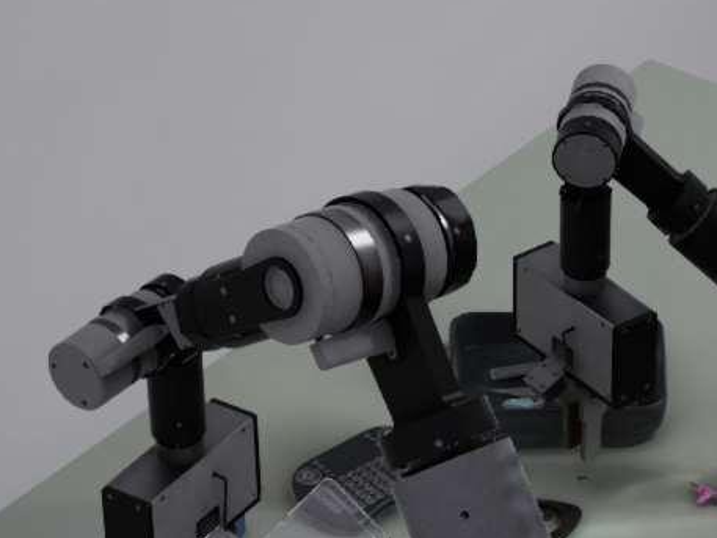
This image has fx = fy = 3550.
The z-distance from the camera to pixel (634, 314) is 2.97 m.
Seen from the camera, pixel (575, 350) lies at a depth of 3.02 m.
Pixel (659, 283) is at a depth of 3.38 m.
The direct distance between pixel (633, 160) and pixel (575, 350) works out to 0.17 m.
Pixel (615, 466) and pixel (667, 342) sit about 0.20 m from each other.
